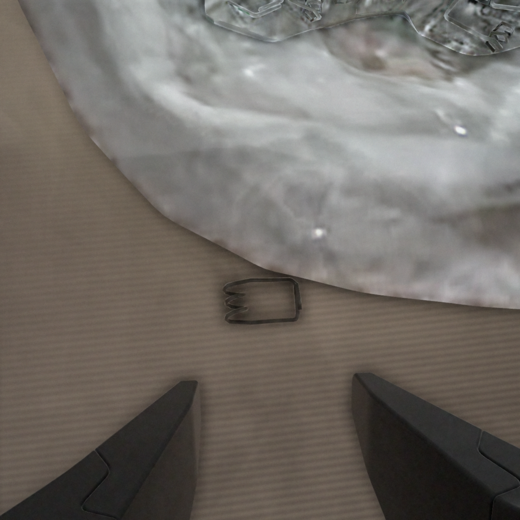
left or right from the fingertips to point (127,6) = left
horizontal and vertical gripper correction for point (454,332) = 0.05 meters to the right, 0.01 meters up
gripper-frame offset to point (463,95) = 0.05 meters to the right, 0.07 meters up, 0.04 meters forward
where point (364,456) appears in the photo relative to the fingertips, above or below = below
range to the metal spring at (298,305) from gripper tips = 0.03 meters
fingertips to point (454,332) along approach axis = 0.02 meters
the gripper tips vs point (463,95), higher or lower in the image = lower
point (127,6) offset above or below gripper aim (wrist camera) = 0.09 meters up
